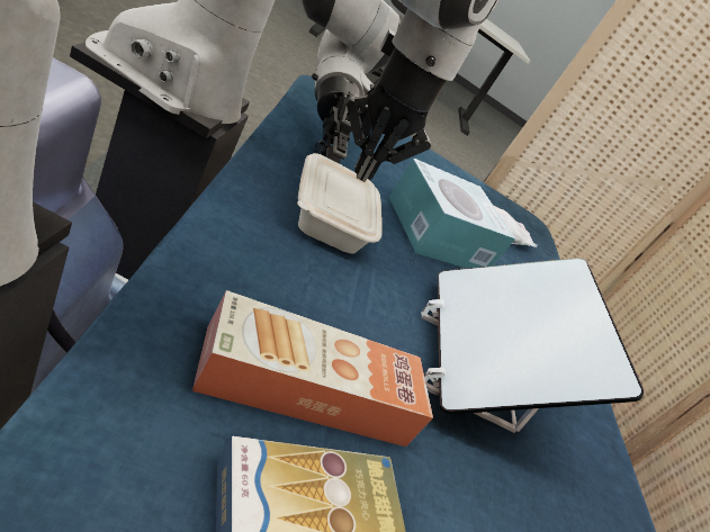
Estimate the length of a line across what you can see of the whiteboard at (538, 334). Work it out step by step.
Real span ≈ 22.2 cm
Opposite edges: (438, 341), (616, 329)
Span in pixels = √((616 - 438)² + (341 - 329)²) = 178 px
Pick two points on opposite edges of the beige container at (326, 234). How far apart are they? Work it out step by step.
Real span ≈ 9.3 cm
Opposite edges: (299, 218), (359, 249)
Span in pixels = √((359 - 299)² + (249 - 218)²) = 68 px
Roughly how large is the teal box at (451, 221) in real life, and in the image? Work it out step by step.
Real span ≈ 23.4 cm
Opposite edges: (390, 195), (509, 246)
Span in pixels = √((509 - 390)² + (246 - 195)²) = 129 px
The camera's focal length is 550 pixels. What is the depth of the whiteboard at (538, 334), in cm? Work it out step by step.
Depth = focal length × real span / span in pixels = 550 × 22.2 / 178 = 68.6 cm
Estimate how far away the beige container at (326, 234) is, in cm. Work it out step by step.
Depth = focal length × real span / span in pixels = 550 × 9.3 / 68 = 75.2 cm
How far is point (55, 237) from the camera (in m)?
0.513
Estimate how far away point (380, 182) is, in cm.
104.2
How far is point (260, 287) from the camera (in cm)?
63.7
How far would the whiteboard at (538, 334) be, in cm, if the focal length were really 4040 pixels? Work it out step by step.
Depth = focal length × real span / span in pixels = 4040 × 22.2 / 178 = 503.9 cm
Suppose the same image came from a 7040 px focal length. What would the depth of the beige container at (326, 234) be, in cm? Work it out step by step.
Depth = focal length × real span / span in pixels = 7040 × 9.3 / 68 = 962.8 cm
